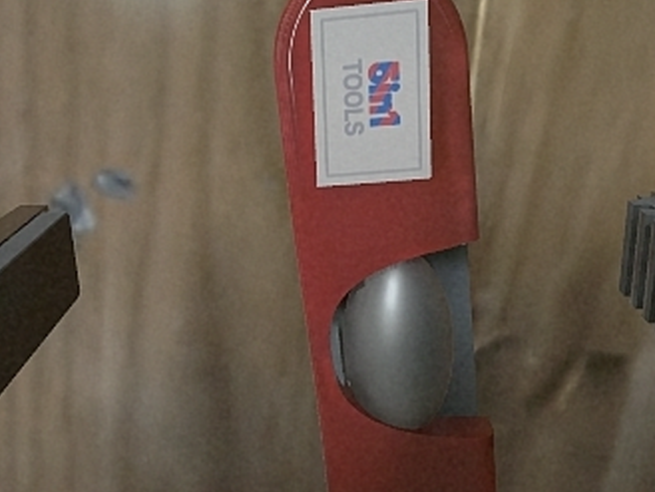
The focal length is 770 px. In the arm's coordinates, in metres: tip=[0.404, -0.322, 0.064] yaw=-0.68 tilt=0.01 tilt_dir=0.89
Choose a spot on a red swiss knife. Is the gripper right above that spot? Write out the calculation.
Red swiss knife: at (371, 305)
Spot straight below the gripper: (348, 186)
Offset right in the picture ≈ 0.004 m
Offset up in the picture ≈ -0.021 m
Picture right, in the arm's axes = (cos(yaw), sin(yaw)) = (cos(-0.68), sin(-0.68)) = (0.778, -0.629)
Picture up, in the arm's axes = (-sin(yaw), cos(yaw)) = (0.629, 0.778)
Move = offset right * picture right + offset up * picture up = 0.004 * (0.778, -0.629) + (-0.021) * (0.629, 0.778) = (-0.010, -0.019) m
Goal = tip + move = (0.404, -0.322) + (-0.010, -0.019) = (0.394, -0.341) m
Length of the move = sqrt((-0.010)^2 + (-0.019)^2) = 0.021 m
Lined up (within 0.02 m)? 0.021 >= 0.02, so no
